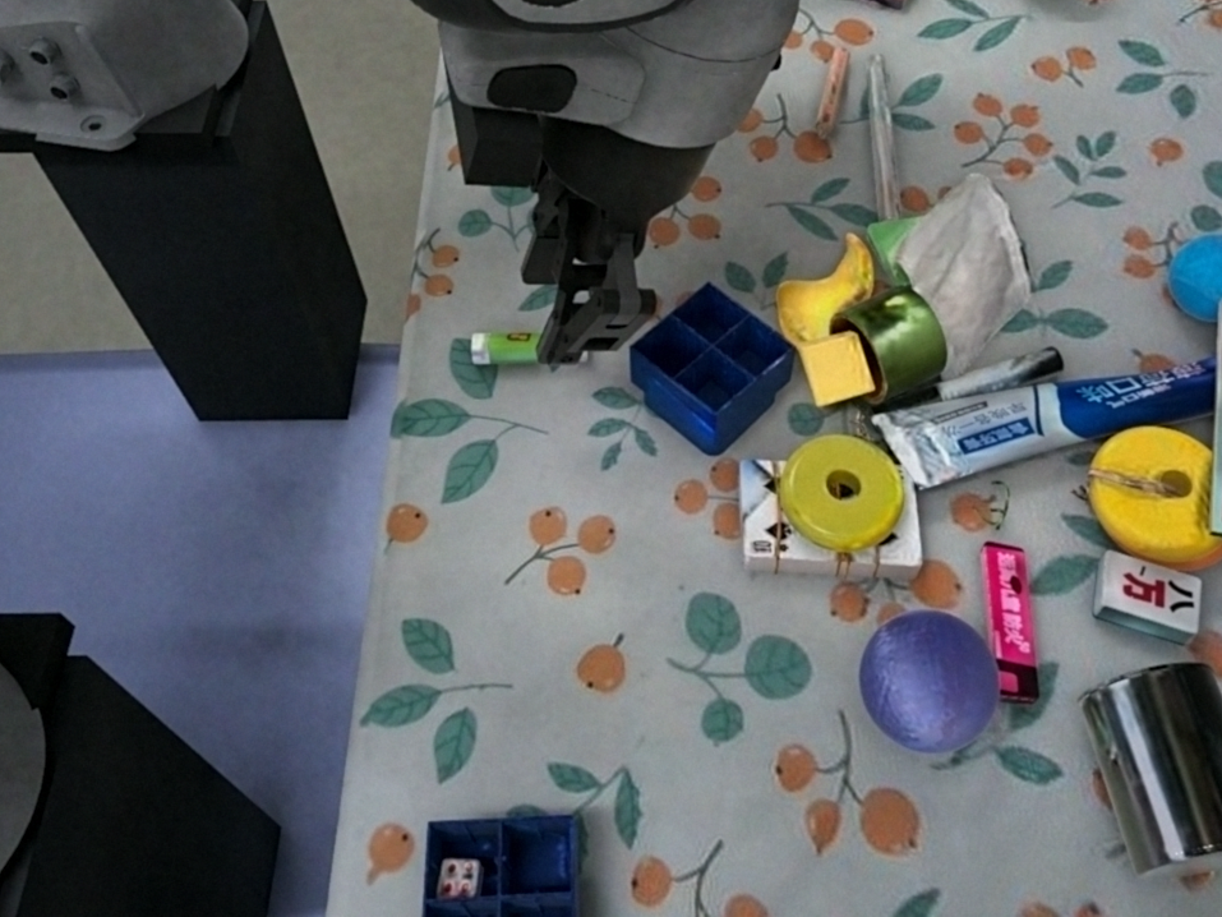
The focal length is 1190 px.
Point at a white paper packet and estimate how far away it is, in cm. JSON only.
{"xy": [973, 250], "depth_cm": 73.3}
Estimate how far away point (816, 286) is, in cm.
71.3
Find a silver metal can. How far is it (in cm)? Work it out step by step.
Position in the image: (1191, 810)
Edge pixels: (1142, 668), (1212, 870)
Span in the image = sqrt((1212 - 1142)^2 + (870 - 668)^2) = 214 px
True span: about 9.0 cm
Depth = focal length * true span / span in the image = 1190 * 9.0 / 214 = 50.0 cm
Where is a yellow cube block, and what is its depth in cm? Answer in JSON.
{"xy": [831, 363], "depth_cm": 66.0}
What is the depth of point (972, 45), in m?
0.871
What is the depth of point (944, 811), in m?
0.562
